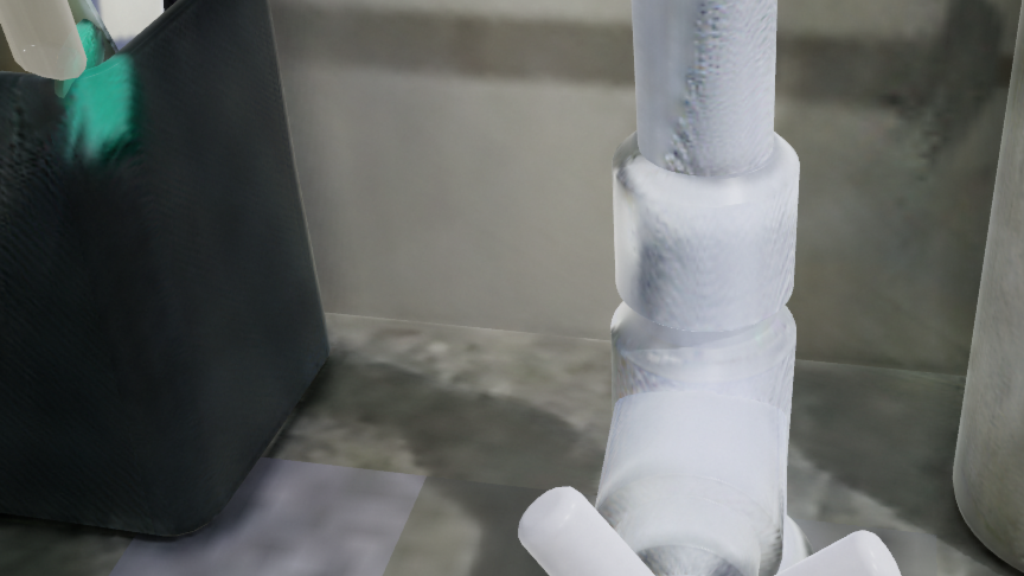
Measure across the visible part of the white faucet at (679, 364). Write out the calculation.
Real size ≈ 2.8 cm
Edge pixels: (611, 367), (793, 360)
Size in the image = sqrt((793 - 611)^2 + (367 - 360)^2) = 182 px
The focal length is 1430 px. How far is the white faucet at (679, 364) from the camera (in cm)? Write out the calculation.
Depth = focal length * real size / size in the image = 1430 * 2.8 / 182 = 22.0 cm
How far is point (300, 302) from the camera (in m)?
0.287
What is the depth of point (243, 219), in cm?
26.0
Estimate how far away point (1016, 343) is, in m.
0.230
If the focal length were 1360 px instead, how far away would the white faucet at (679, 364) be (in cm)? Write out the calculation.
Depth = focal length * real size / size in the image = 1360 * 2.8 / 182 = 20.9 cm
